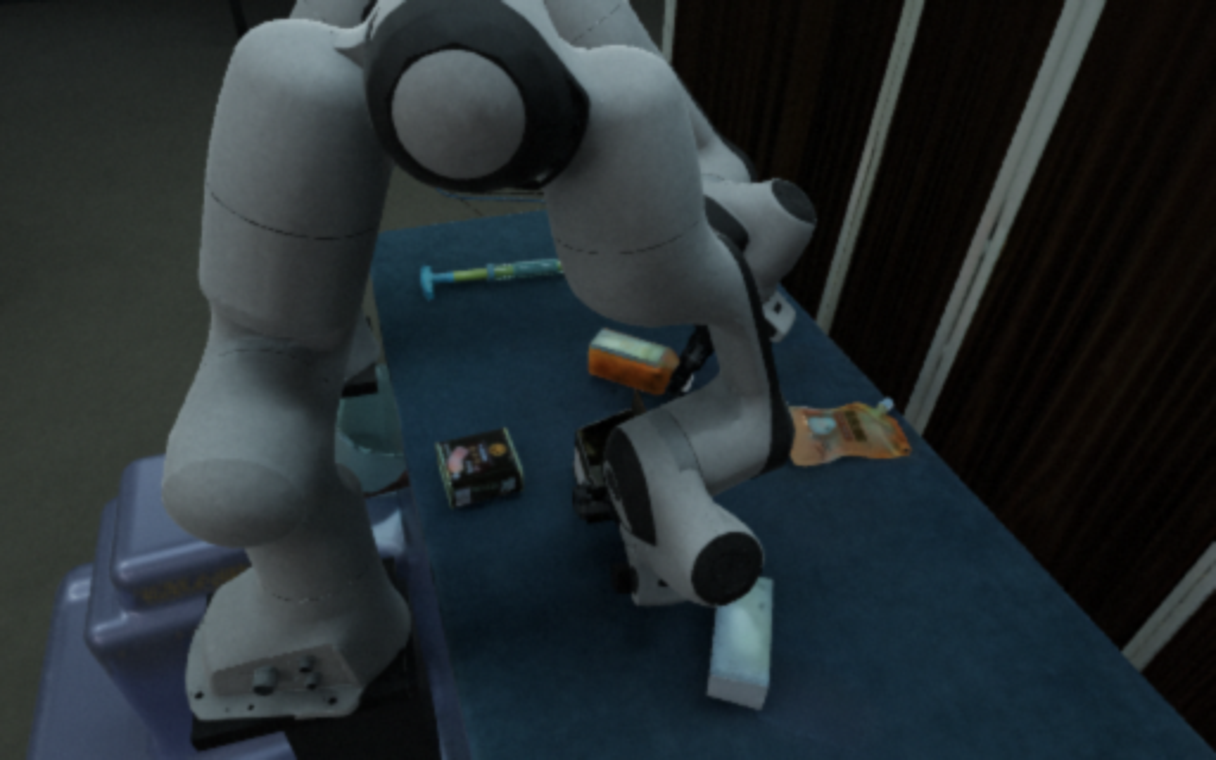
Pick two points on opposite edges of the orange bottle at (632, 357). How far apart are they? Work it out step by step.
True size ≈ 7.1 cm
Opposite edges: (624, 384), (639, 340)
Size in pixels = √((639 - 624)² + (384 - 340)²) = 46 px
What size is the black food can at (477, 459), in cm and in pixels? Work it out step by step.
True size ≈ 9.1 cm
Opposite edges: (472, 435), (488, 500)
Size in pixels = √((488 - 472)² + (500 - 435)²) = 67 px
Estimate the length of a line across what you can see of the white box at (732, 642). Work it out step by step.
True size ≈ 5.9 cm
Opposite edges: (712, 641), (768, 644)
Size in pixels = √((768 - 712)² + (644 - 641)²) = 56 px
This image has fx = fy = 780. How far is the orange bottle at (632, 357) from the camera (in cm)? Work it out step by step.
Distance from the camera = focal length × true size / size in pixels = 780 × 7.1 / 46 = 120.4 cm
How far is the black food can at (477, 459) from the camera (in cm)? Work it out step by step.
Distance from the camera = focal length × true size / size in pixels = 780 × 9.1 / 67 = 105.9 cm
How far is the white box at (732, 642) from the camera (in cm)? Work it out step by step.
Distance from the camera = focal length × true size / size in pixels = 780 × 5.9 / 56 = 82.2 cm
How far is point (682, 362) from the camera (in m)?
1.065
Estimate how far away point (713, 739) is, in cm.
78.3
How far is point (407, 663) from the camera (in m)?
0.837
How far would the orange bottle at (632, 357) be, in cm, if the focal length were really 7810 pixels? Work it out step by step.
Distance from the camera = focal length × true size / size in pixels = 7810 × 7.1 / 46 = 1205.5 cm
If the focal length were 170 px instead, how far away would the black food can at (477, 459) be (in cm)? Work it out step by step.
Distance from the camera = focal length × true size / size in pixels = 170 × 9.1 / 67 = 23.1 cm
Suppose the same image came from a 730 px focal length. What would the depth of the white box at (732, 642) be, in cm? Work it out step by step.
Distance from the camera = focal length × true size / size in pixels = 730 × 5.9 / 56 = 76.9 cm
